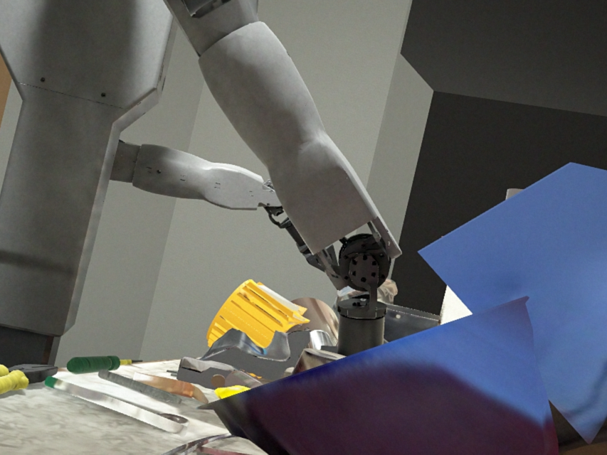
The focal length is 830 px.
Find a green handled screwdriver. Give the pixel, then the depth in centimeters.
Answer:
(89, 362), 115.2 centimeters

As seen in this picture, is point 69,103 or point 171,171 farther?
point 171,171

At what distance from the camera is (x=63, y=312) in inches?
57.58

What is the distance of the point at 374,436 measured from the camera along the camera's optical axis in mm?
505

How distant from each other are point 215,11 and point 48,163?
595 mm

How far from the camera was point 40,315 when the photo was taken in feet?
4.78

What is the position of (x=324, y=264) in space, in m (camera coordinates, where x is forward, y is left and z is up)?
(1.013, -0.025, -0.046)

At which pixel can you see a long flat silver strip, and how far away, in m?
(54, 381), 1.032 m

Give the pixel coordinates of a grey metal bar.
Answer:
[109,377]

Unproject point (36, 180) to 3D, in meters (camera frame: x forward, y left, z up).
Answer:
(1.443, 0.461, 0.081)

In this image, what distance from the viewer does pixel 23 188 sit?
4.725 ft

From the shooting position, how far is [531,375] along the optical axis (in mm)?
452

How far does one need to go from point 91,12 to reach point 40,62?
4.84 inches

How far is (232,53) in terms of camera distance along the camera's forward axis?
970mm

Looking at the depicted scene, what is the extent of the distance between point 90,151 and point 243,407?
36.37 inches

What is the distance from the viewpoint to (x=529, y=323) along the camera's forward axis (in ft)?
1.53

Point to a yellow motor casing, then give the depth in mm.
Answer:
[258,327], 1382 mm

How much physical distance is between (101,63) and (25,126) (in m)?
0.17

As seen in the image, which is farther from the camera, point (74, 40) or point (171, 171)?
point (171, 171)

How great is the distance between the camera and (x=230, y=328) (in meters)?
1.39

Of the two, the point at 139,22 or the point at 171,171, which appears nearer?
the point at 139,22
